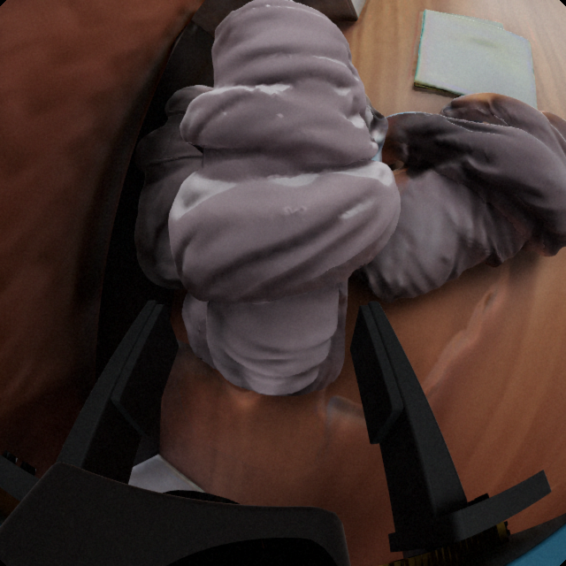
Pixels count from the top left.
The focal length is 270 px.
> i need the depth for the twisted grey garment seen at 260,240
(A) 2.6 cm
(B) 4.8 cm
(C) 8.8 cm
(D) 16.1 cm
B
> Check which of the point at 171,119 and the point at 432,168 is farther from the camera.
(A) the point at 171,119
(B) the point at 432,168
A
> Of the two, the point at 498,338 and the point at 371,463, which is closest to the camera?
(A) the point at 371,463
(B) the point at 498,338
B
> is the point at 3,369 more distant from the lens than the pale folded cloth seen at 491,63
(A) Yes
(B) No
B
